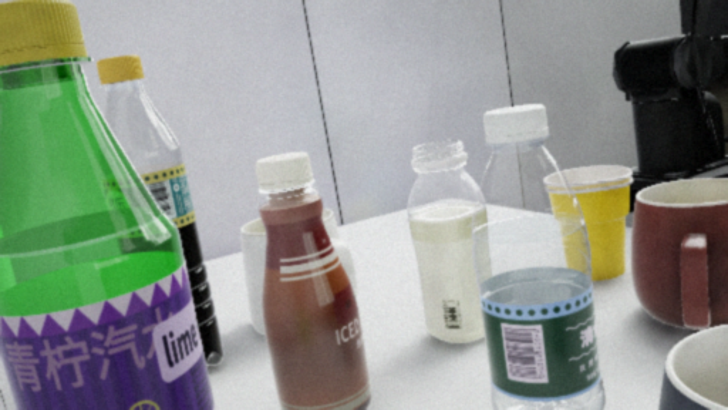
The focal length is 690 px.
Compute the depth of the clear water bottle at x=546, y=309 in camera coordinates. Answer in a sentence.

From the lens, the clear water bottle at x=546, y=309 is about 0.340 metres away.

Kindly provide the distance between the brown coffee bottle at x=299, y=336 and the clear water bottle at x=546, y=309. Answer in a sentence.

The clear water bottle at x=546, y=309 lies at a distance from the brown coffee bottle at x=299, y=336 of about 0.138 metres.

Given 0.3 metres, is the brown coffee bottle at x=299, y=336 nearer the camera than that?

no

